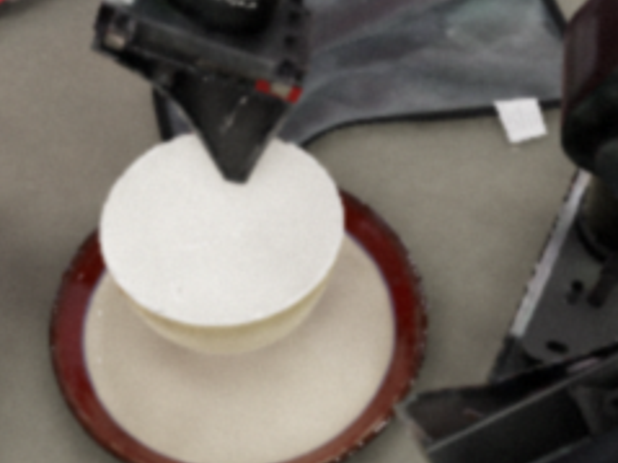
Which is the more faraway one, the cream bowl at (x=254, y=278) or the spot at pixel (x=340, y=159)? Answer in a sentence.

The spot at pixel (x=340, y=159) is deeper.

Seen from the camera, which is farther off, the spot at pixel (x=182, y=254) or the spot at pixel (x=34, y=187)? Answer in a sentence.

The spot at pixel (x=34, y=187) sits farther back.

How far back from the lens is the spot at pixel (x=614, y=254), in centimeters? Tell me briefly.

About 61.5 centimeters from the camera.

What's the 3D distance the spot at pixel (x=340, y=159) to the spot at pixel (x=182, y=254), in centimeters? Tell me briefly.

Looks like 14.8 centimeters.

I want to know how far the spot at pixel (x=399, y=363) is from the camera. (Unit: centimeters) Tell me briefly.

Maybe 60.7 centimeters.

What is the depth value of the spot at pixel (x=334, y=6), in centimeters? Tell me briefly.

Maybe 79.1 centimeters.

